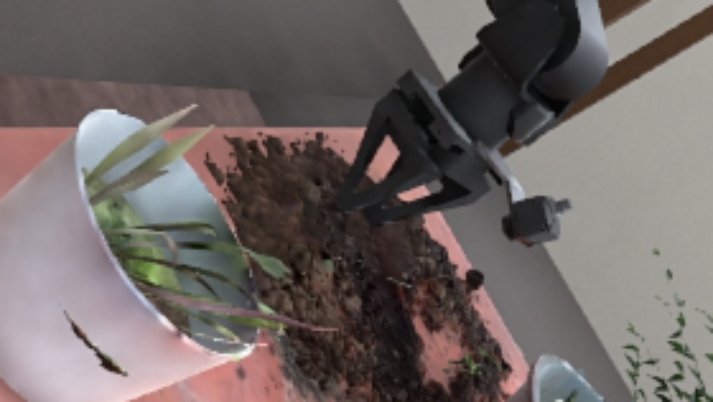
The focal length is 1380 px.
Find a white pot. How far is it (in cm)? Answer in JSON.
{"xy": [59, 255], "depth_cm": 53.4}
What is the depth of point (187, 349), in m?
0.538
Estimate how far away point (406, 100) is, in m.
0.943
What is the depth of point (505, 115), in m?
0.925
